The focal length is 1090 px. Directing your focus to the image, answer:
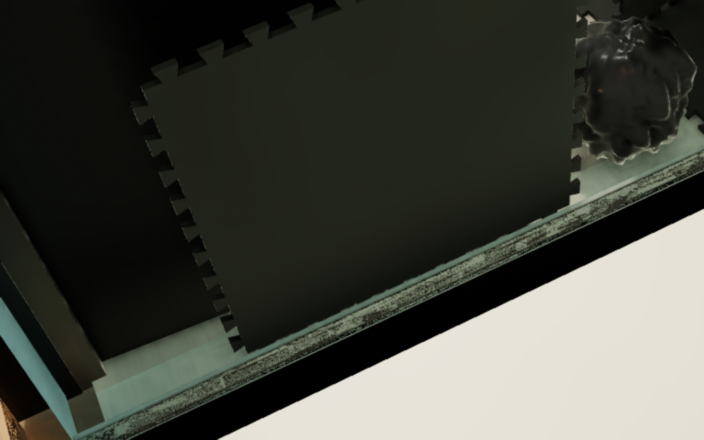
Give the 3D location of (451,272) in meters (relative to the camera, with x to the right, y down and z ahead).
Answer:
(0.152, 0.081, 1.664)

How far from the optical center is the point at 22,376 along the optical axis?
1.604 meters

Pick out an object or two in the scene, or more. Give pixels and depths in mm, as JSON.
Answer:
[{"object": "foam mat", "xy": [390, 131], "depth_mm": 1433}]

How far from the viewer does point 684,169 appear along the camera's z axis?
5.716ft

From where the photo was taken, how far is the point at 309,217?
58.49 inches

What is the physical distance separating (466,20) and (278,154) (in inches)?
11.35

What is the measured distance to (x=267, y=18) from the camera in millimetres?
1369

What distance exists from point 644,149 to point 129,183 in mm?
820

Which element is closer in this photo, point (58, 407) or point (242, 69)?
point (242, 69)

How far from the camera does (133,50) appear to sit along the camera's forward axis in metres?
1.331

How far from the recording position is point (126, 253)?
1.563 meters

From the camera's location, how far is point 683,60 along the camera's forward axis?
1684mm

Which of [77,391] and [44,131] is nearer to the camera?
[44,131]

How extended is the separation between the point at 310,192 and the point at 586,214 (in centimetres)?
50.0

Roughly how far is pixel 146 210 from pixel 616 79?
733 mm

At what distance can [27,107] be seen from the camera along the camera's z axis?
1333 millimetres

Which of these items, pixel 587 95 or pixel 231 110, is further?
pixel 587 95

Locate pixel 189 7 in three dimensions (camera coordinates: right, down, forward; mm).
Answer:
(-197, -258, 1317)
